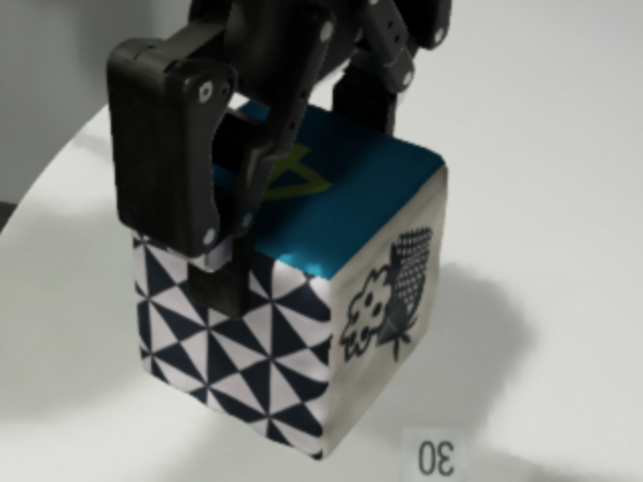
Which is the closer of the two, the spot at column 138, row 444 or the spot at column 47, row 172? the spot at column 138, row 444
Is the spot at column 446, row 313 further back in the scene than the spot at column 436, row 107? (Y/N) N
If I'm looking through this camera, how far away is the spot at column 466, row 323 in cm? 70.1 cm
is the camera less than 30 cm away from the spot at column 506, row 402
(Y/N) N
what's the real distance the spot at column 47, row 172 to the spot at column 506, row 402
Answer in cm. 31.5 cm
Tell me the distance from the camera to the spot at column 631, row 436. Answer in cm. 64.5 cm
